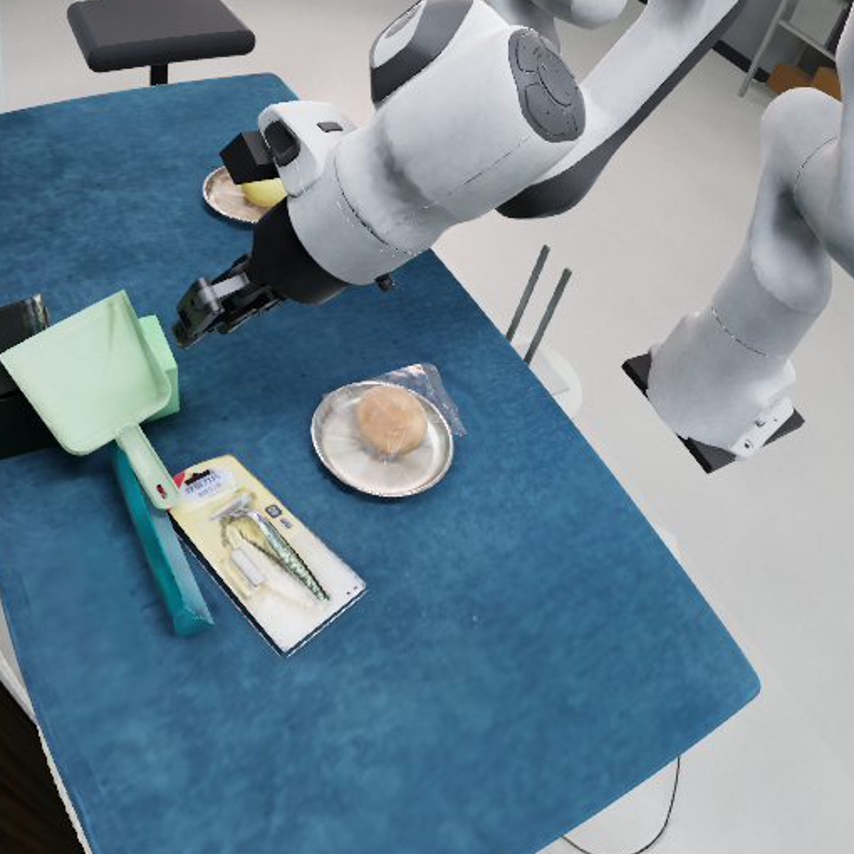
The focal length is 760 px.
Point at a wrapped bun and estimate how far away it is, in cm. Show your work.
Position in the image: (386, 406)
Edges: (377, 377), (414, 451)
Apparent span = √((414 - 377)² + (451 - 377)²) = 83 px
Actual span ≈ 8.4 cm
Depth = focal length × actual span / apparent span = 760 × 8.4 / 83 = 76.9 cm
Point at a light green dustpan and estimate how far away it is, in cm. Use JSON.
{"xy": [84, 364], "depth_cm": 60.1}
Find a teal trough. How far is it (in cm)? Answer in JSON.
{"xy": [182, 603], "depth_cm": 52.7}
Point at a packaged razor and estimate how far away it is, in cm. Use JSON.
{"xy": [270, 566], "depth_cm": 61.7}
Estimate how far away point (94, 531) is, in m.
0.606
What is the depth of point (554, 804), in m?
0.541
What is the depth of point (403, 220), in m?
0.423
